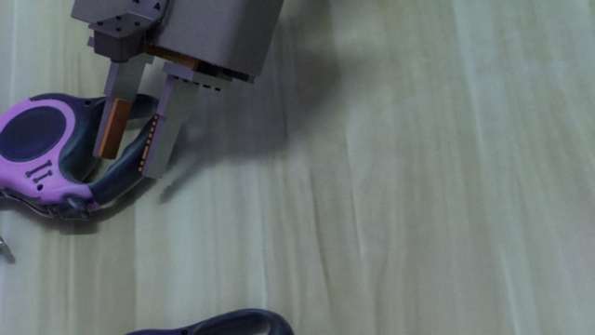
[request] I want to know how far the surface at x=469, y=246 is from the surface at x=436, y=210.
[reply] Measured point to point, the surface at x=469, y=246 and the surface at x=436, y=210 are 0.037 meters apart.
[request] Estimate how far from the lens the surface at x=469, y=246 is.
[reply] From the lens, the surface at x=469, y=246 is about 1.109 meters away.
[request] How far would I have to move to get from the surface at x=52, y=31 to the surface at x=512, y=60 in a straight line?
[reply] The segment joining the surface at x=52, y=31 and the surface at x=512, y=60 has a length of 0.351 meters.
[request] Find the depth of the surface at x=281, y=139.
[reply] The z-distance from the camera to the surface at x=281, y=139 is 1.217 meters.
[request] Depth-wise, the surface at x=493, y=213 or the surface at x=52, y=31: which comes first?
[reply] Comparing the surface at x=493, y=213 with the surface at x=52, y=31, the nearer to the camera is the surface at x=493, y=213.
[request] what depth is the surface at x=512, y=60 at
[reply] From where the picture was taken, the surface at x=512, y=60 is about 1.198 meters away.
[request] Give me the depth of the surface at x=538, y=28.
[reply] The range from the camera to the surface at x=538, y=28 is 1.210 meters.
